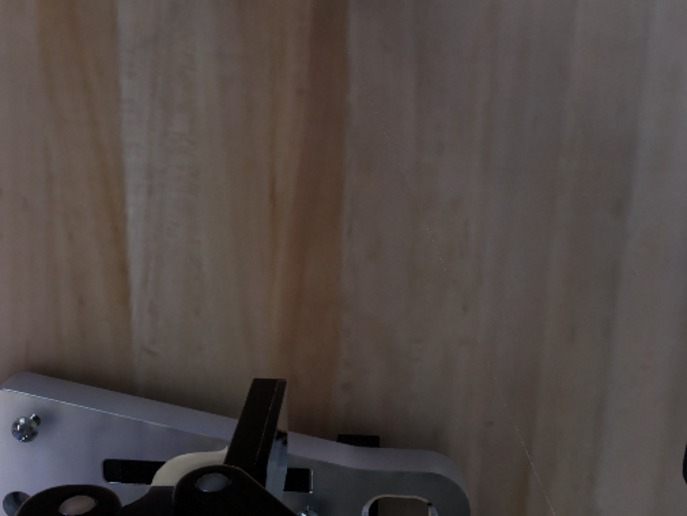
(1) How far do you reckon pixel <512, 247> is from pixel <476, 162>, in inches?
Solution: About 1.8 inches.
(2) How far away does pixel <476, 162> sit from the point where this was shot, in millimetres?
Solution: About 337 millimetres.
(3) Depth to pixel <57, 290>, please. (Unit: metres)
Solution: About 0.346 metres.
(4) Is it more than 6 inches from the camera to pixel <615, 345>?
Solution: Yes.
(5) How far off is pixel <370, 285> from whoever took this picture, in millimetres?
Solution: About 350 millimetres.
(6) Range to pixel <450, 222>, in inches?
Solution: About 13.5 inches.
